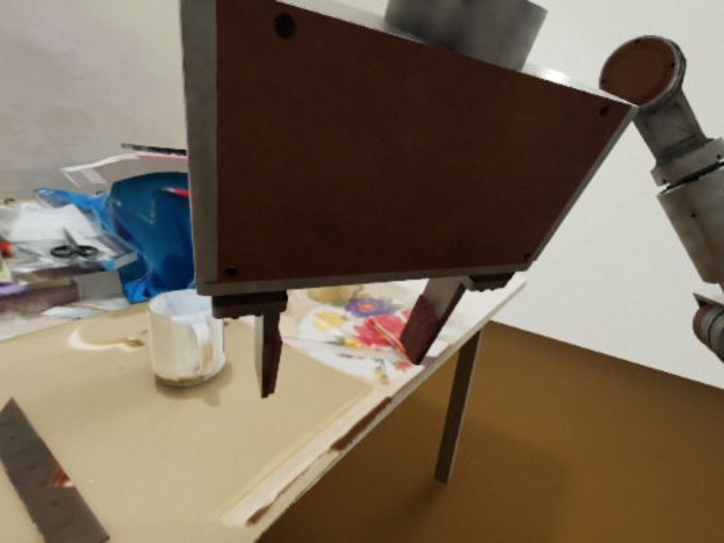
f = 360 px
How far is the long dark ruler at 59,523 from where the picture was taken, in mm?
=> 290
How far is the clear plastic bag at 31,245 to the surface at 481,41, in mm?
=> 784
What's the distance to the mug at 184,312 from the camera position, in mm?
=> 497
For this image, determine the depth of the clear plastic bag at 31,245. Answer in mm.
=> 633
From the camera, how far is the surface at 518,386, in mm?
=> 1801
